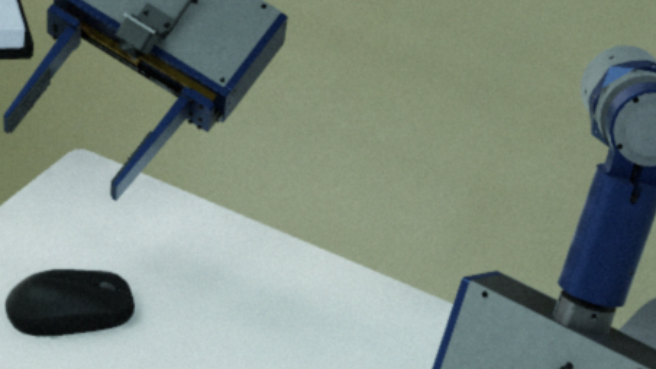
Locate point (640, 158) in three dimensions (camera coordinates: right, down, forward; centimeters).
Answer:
(19.0, -1.6, 203.1)

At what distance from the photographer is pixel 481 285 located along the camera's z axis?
208.3cm

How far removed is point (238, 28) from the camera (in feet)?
8.040

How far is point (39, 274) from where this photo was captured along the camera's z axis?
2467mm

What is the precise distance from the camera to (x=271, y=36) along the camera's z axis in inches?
96.44

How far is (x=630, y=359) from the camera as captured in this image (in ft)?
6.660

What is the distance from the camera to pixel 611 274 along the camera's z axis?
2038mm

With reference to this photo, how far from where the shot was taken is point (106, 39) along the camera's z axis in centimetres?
245.8

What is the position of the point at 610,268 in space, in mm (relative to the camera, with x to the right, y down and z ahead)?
(172, 51, 2037)

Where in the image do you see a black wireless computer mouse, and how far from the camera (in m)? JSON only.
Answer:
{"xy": [77, 311], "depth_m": 2.454}

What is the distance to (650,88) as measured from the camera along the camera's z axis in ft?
6.626

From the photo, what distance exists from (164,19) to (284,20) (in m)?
0.089
